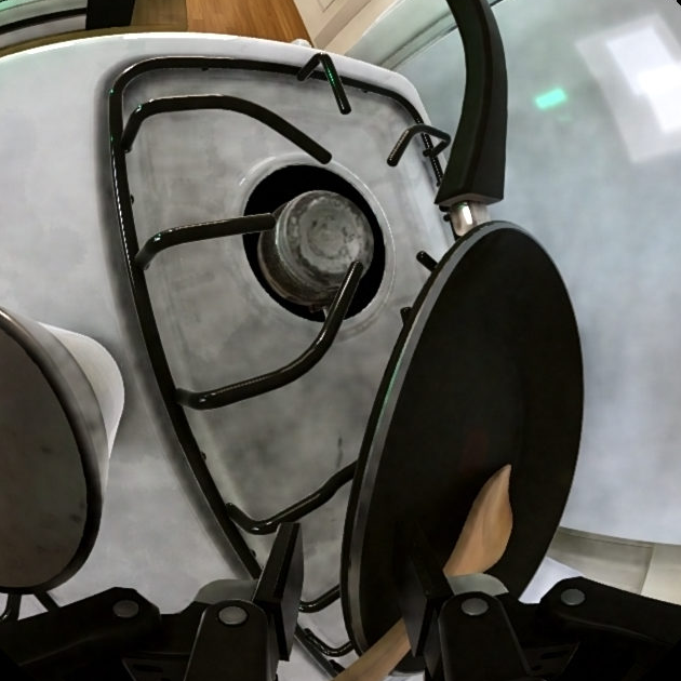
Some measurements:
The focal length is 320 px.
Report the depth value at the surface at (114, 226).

about 10.6 centimeters

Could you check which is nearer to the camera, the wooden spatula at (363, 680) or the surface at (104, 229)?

the wooden spatula at (363, 680)

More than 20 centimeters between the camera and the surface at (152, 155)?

no

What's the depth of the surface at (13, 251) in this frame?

about 7.6 centimeters

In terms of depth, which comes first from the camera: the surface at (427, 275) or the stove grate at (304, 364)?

the stove grate at (304, 364)

